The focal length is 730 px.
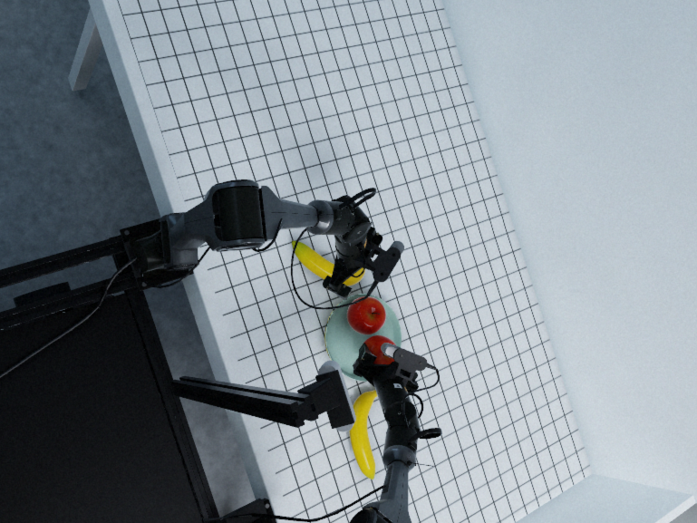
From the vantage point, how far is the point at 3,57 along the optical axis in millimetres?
2041

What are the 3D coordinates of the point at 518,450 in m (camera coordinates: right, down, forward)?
(0.411, 0.454, 1.759)

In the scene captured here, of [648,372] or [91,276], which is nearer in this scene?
[648,372]

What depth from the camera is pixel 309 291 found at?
156.0 centimetres

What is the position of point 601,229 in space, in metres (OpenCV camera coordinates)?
(0.552, -0.069, 1.579)

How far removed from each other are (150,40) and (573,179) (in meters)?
0.943

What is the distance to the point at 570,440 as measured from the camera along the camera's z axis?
1.831m

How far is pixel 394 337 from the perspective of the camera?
162.6 cm

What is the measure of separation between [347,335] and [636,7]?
2.835ft

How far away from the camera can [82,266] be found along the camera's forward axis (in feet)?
6.822

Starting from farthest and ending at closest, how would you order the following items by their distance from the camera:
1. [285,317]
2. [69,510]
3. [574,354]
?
[574,354] → [285,317] → [69,510]

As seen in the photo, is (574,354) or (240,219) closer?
(240,219)

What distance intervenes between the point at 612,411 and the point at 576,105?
2.384 ft

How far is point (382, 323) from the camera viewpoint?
5.049 feet

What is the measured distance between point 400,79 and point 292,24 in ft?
0.936

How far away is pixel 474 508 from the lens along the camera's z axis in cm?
168.7

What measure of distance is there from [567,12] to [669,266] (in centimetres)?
55.8

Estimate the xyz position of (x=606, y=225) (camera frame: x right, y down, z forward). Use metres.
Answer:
(0.557, -0.078, 1.562)

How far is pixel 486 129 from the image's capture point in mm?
1800

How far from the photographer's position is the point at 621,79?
1416 mm

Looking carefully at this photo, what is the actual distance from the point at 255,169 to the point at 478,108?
613mm

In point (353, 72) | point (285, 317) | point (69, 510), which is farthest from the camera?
point (353, 72)
